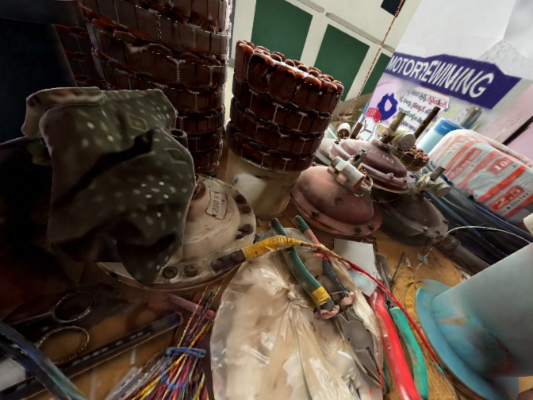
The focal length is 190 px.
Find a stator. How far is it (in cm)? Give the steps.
Position in the image: (311, 94)
Endpoints: (234, 58), (339, 102)
Apparent size = sqrt((339 - 234)^2 + (102 - 58)^2) = 114 px
Actual size: about 11.1 cm
Depth = focal length * actual size / apparent size = 190 * 11.1 / 114 = 18.5 cm
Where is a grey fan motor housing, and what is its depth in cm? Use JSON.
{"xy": [417, 220], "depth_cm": 35.0}
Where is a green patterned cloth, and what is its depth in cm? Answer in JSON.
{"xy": [62, 221], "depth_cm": 10.8}
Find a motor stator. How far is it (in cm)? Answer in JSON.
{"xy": [113, 12], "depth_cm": 13.9}
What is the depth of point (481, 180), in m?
0.392
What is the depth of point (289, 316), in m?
0.174
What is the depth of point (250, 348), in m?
0.151
